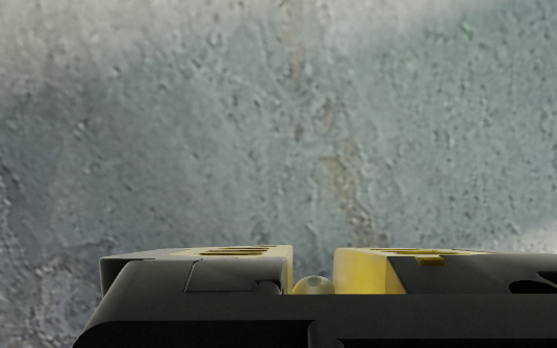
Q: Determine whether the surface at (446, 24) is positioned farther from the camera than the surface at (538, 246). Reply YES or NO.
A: NO.
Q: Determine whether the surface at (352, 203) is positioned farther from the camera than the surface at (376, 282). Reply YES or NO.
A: YES.
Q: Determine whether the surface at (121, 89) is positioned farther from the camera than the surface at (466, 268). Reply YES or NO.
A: YES.
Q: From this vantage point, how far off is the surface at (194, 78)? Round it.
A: 15 centimetres.
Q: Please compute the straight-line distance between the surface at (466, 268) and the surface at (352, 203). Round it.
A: 9 centimetres.
